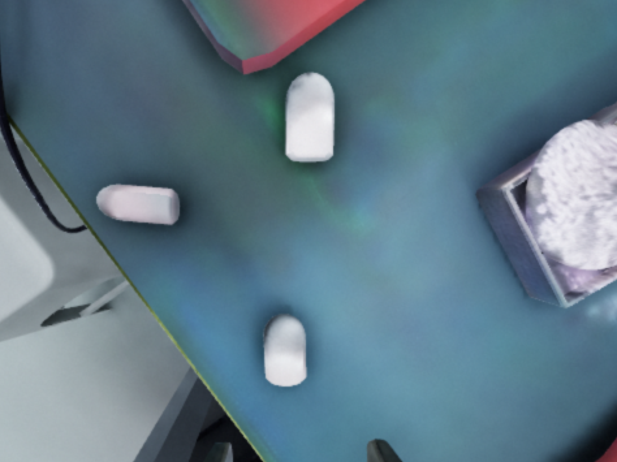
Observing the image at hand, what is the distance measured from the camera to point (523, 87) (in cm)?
15.5

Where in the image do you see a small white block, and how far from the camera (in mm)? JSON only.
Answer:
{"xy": [316, 119], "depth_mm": 131}

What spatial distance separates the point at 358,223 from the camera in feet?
0.488

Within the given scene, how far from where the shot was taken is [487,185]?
0.150 metres

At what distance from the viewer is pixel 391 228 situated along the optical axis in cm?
15.0

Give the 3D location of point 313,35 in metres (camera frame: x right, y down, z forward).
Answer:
(0.000, -0.081, 0.141)

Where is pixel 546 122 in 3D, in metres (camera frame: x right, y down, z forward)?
(0.109, -0.047, 0.157)

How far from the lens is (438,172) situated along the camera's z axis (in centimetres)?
15.2

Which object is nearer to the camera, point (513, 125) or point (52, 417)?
point (513, 125)

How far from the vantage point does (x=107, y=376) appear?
856 mm

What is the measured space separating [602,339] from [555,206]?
0.092 meters

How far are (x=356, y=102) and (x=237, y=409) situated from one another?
16.6cm

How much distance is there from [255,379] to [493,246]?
140 millimetres

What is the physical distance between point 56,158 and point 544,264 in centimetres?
22.7

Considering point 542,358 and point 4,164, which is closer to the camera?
point 542,358

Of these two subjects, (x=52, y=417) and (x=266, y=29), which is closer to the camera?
(x=266, y=29)

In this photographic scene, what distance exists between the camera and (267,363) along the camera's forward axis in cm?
13.5

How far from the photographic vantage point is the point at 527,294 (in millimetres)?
159
